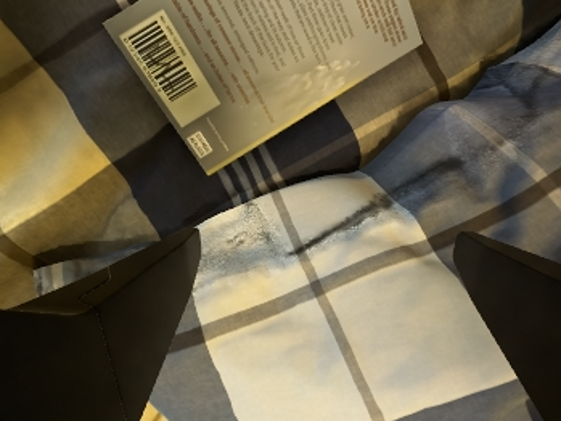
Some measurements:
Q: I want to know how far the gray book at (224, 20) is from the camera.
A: Seen from the camera, the gray book at (224, 20) lies at a depth of 18.5 cm.
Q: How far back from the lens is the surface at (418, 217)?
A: Along the camera's viewing axis, the surface at (418, 217) is 19.7 cm out.
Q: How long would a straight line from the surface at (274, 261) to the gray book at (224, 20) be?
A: Measured in 3D, the distance from the surface at (274, 261) to the gray book at (224, 20) is 14.9 cm.
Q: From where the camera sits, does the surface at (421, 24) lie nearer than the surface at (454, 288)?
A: No
